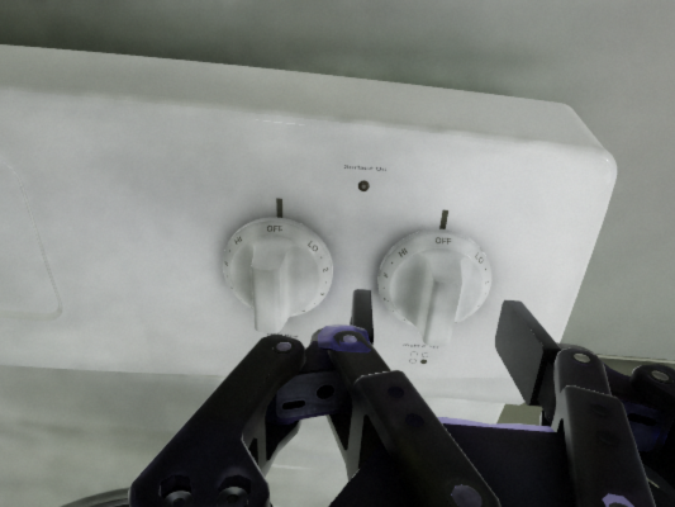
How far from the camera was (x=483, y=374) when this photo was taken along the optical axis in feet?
0.75

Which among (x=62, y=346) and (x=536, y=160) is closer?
(x=536, y=160)

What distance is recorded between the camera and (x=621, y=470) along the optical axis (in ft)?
0.25

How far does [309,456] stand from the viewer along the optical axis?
32.7 cm

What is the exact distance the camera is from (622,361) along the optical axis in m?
0.41

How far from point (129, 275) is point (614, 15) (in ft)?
0.92

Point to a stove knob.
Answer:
[274,268]

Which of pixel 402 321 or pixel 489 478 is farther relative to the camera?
pixel 402 321

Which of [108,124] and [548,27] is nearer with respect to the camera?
[108,124]

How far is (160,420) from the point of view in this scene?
1.048ft

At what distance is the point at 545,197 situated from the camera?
0.590 feet

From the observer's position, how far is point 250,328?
0.22 metres

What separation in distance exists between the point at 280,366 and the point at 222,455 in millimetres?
30

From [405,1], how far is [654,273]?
0.939 feet

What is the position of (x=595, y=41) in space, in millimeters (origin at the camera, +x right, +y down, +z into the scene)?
(138, -114, 224)

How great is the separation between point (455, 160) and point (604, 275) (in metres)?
0.24

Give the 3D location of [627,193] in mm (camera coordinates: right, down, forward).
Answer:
(198, -41, 286)

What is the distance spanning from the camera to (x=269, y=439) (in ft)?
0.38
